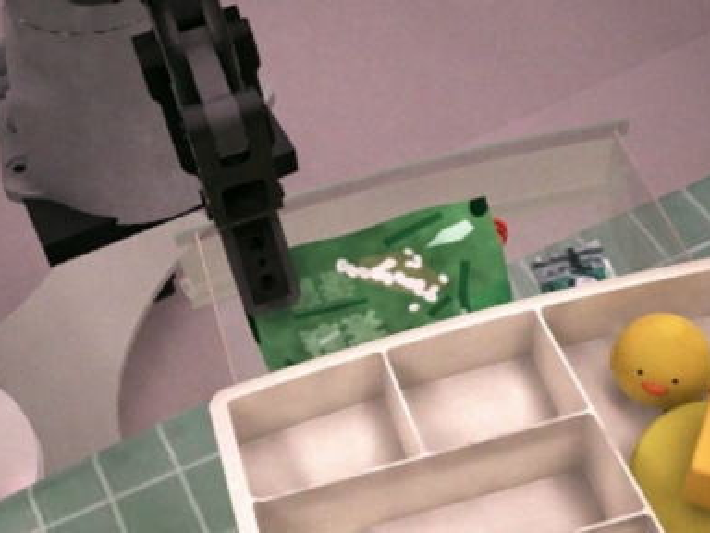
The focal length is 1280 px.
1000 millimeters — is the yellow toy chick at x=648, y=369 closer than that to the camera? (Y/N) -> Y
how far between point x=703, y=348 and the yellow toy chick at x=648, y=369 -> It's about 20 millimeters.
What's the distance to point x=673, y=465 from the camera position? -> Estimated at 437 millimeters.
